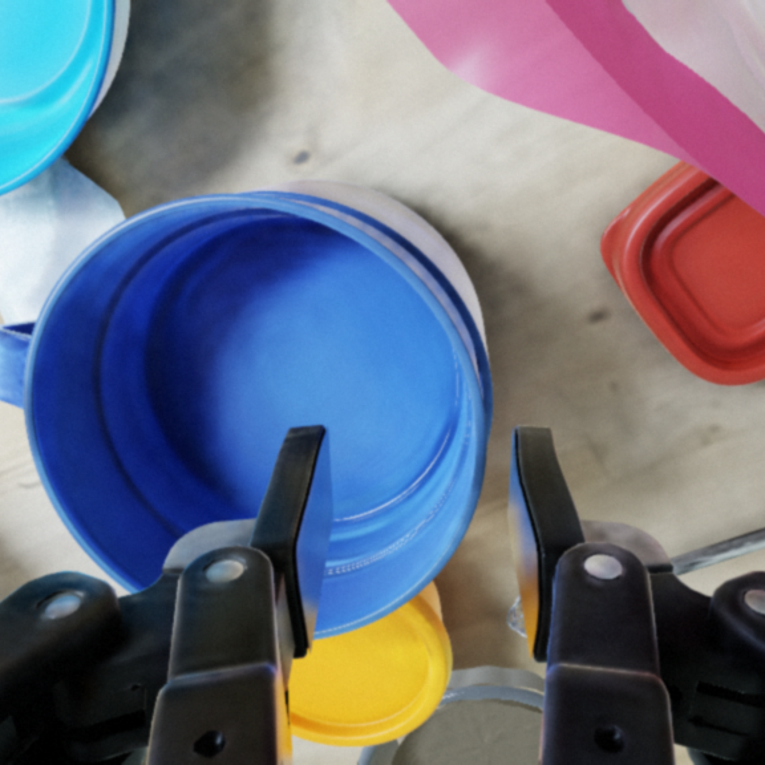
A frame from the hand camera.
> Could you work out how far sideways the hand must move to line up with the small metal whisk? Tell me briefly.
That's 0.103 m right.
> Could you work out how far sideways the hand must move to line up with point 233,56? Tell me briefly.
That's 0.054 m left.
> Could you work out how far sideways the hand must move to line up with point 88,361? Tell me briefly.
That's 0.085 m left.
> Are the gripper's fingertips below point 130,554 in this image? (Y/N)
N.
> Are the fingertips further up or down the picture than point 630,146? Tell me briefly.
In the picture, the fingertips appear further down.
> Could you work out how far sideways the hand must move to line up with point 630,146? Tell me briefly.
That's 0.058 m right.
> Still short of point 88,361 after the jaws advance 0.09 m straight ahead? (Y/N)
N
